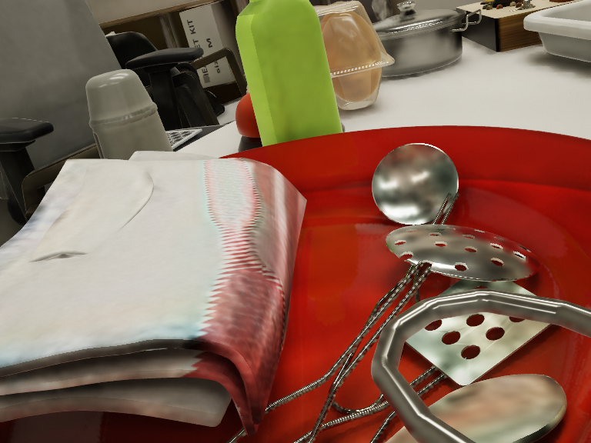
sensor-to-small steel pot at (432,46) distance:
45.2 cm
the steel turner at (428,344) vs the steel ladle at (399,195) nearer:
the steel turner
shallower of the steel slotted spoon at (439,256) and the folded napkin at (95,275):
the folded napkin
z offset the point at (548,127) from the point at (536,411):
17.3 cm
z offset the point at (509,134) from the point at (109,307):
10.5 cm
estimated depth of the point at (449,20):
44.4 cm
